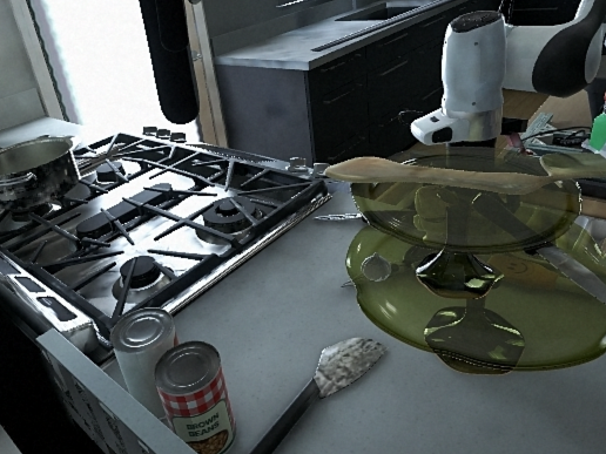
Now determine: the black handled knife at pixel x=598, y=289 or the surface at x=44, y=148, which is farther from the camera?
surface at x=44, y=148
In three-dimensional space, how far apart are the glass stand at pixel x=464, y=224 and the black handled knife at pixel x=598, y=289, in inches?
7.1
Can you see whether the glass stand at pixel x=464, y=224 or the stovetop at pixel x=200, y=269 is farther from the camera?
stovetop
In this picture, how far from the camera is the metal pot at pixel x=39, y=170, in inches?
39.2
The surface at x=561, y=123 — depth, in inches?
64.4
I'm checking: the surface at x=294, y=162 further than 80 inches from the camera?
no
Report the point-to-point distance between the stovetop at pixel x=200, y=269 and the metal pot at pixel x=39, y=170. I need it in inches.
19.5
